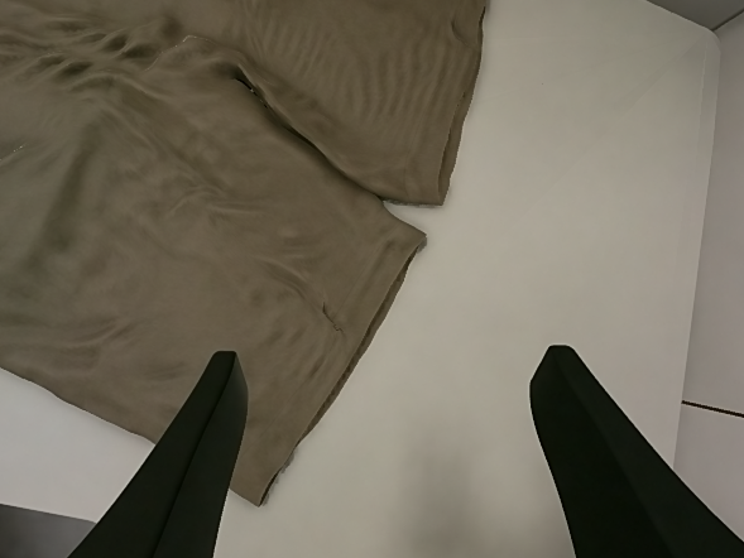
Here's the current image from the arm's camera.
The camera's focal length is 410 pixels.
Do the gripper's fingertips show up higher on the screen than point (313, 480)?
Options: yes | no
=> yes
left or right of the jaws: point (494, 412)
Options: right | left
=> right
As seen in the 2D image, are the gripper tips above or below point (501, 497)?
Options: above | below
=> above
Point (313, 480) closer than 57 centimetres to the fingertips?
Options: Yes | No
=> Yes
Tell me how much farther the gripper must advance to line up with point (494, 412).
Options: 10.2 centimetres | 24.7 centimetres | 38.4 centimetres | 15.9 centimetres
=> 10.2 centimetres
